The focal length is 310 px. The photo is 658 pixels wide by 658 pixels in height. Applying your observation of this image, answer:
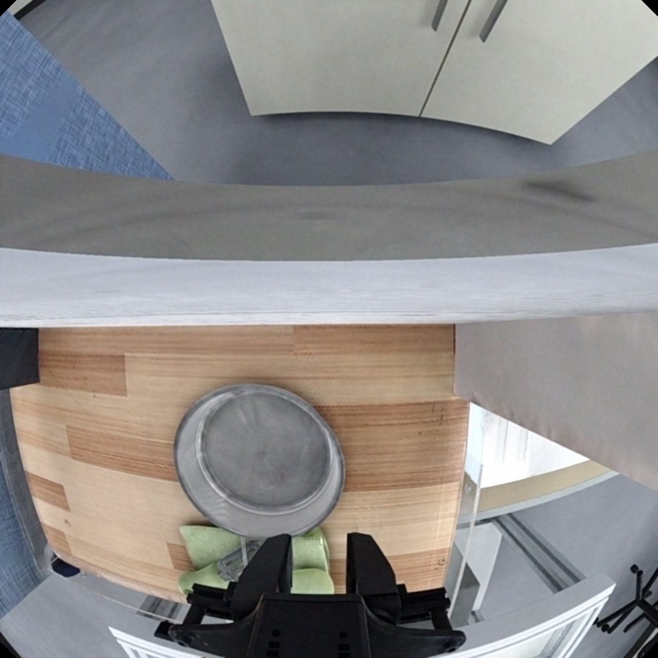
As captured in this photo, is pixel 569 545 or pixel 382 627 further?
pixel 569 545

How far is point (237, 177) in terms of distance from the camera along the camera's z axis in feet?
2.35

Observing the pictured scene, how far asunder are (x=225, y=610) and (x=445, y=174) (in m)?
0.90

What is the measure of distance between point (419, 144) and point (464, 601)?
104.5cm

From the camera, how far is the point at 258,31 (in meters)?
0.39

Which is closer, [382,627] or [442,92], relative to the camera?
[382,627]

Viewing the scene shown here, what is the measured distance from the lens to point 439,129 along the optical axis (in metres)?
0.72

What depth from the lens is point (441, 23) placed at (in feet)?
1.16

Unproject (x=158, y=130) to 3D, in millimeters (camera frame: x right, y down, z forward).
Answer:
(-517, -601, 717)

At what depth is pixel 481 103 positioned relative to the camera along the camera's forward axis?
0.58m

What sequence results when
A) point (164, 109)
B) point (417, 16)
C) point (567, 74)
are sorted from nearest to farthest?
point (417, 16), point (567, 74), point (164, 109)

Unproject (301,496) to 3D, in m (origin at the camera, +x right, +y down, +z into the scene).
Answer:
(-0.018, 0.109, 0.183)

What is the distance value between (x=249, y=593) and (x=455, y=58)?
81.2cm

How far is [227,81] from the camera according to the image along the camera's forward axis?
720mm

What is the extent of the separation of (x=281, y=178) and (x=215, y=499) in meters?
0.74

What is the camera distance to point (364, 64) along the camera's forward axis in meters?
0.50

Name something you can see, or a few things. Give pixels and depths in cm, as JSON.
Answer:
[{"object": "silver metal pan", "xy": [279, 459], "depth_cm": 18.4}, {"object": "grey-edged beige panel", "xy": [538, 499], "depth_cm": 26.7}]

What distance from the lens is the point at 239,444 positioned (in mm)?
184
